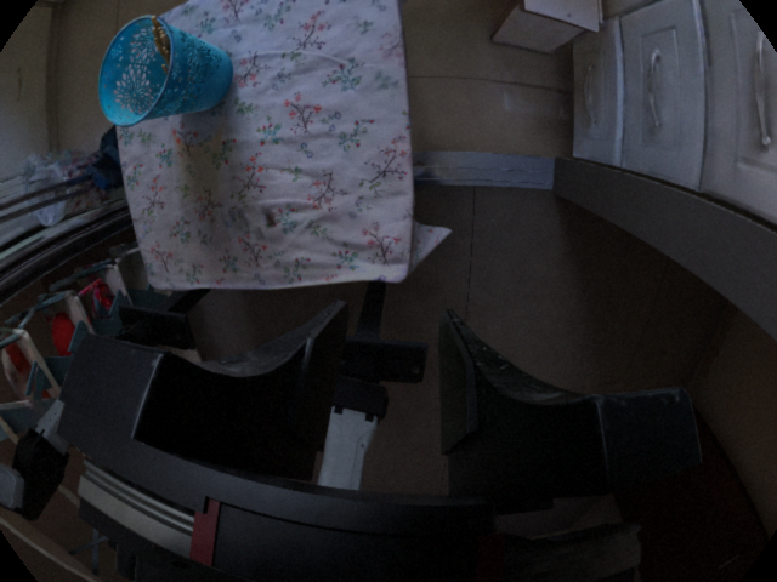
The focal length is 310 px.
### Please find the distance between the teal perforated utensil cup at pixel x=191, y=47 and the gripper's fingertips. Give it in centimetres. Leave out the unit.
36

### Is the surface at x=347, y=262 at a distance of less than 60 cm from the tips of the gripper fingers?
yes

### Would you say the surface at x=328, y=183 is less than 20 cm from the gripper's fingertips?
no

